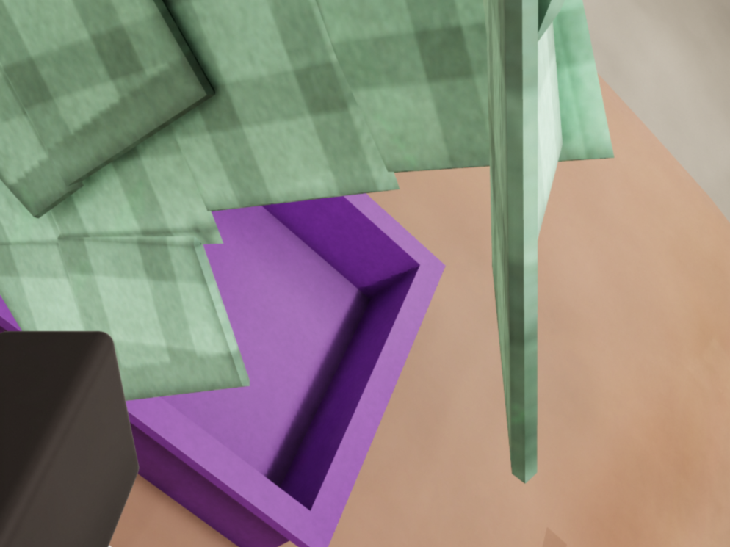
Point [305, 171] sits 18.2 centimetres from the gripper's fingertips.
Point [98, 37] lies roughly 21.9 centimetres from the fingertips.
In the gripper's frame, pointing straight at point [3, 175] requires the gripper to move down.
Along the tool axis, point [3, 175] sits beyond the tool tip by 21.1 centimetres.
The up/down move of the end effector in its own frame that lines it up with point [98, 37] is 1.6 centimetres down.
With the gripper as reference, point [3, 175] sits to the left.
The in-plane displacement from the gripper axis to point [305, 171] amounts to 4.6 centimetres to the left and 5.0 centimetres down.
